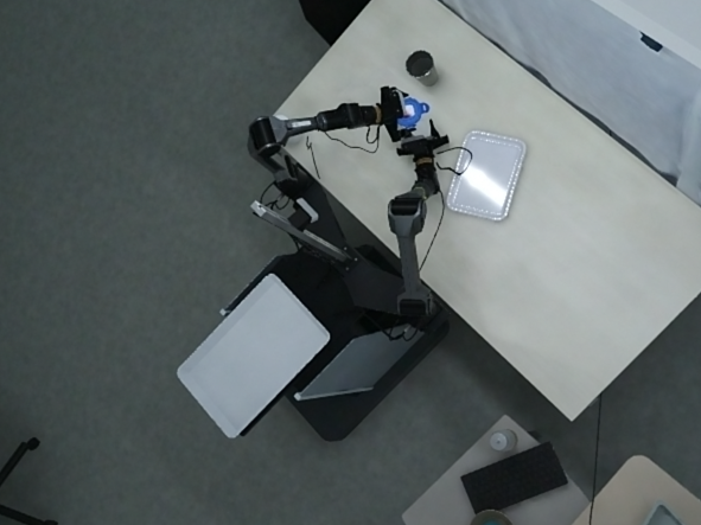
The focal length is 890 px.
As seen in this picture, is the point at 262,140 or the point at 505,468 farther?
the point at 505,468

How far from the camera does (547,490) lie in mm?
2561

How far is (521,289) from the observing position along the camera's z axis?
261.3cm

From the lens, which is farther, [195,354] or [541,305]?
[195,354]

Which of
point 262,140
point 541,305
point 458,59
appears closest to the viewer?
point 262,140

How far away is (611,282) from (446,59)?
0.870 m

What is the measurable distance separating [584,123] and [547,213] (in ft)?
0.948

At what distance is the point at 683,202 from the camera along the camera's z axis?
2.499 m

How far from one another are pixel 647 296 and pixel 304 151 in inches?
46.12

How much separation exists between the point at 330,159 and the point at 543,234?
28.93 inches

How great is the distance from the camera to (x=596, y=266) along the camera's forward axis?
2.552 meters

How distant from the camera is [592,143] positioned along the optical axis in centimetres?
260.9

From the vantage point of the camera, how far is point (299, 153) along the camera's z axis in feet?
9.590

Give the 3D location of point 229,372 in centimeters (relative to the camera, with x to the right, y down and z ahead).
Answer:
(-38.9, 35.4, 284.2)

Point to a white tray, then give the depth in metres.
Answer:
[484,183], 2.697 metres

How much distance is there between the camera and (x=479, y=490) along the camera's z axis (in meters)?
2.620

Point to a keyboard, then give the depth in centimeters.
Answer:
(542, 471), 256.9 centimeters

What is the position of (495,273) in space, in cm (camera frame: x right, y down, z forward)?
(43.3, 3.2, 264.7)

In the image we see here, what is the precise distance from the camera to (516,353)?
101.95 inches

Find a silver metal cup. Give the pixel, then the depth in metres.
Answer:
(427, 71), 2.731 metres
